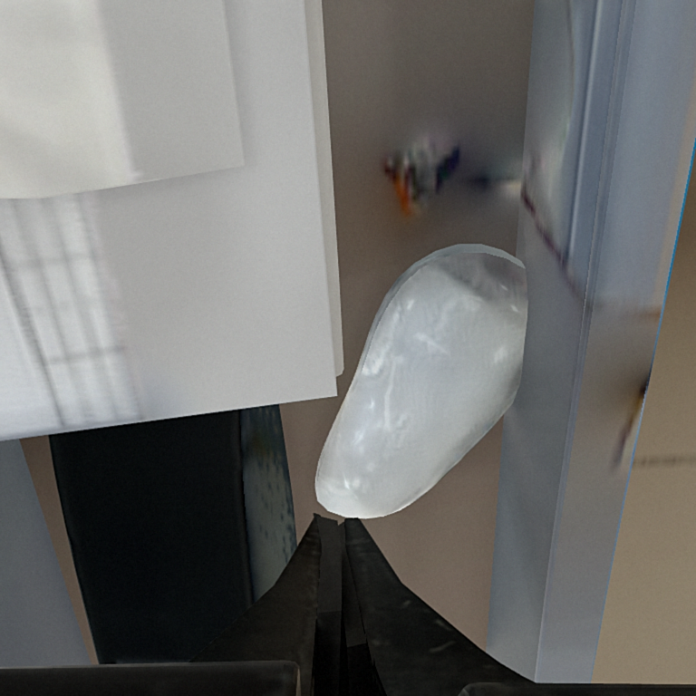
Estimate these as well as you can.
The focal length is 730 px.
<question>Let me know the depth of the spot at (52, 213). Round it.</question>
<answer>It's 4 inches away.</answer>
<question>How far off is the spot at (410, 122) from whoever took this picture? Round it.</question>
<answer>5 inches or so.</answer>
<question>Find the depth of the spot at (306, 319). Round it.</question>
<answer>Close to 4 inches.</answer>
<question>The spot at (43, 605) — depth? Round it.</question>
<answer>The depth is 6 inches.</answer>
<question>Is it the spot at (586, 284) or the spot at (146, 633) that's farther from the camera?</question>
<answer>I'd go with the spot at (146, 633).</answer>
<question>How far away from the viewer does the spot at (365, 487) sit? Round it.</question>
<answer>It's about 6 inches away.</answer>
